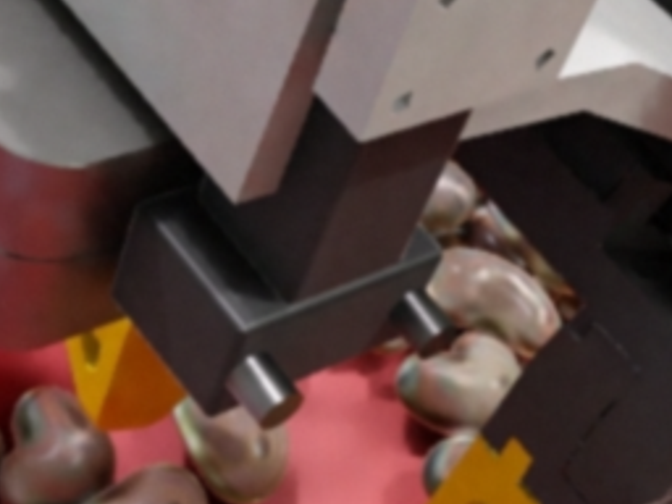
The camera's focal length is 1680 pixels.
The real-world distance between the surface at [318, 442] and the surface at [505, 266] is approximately 5.5 cm.
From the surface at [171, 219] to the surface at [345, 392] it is 23.3 cm.
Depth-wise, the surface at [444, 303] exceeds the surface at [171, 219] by 22.7 cm.
